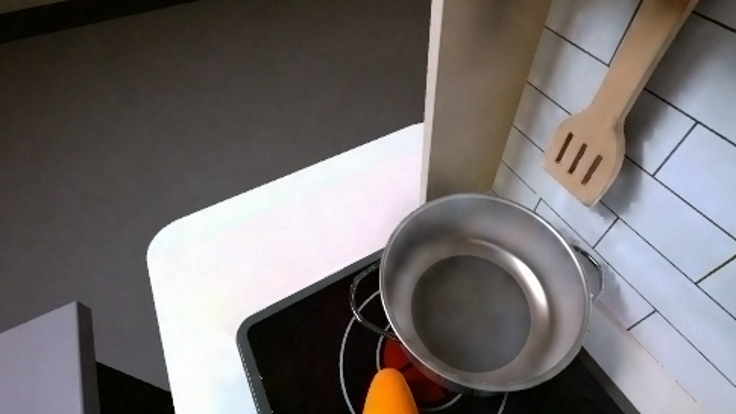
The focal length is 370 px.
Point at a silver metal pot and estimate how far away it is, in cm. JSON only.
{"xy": [495, 308], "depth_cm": 25.6}
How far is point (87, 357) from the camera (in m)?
0.355
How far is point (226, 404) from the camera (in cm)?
22.2
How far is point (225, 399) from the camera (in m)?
0.224
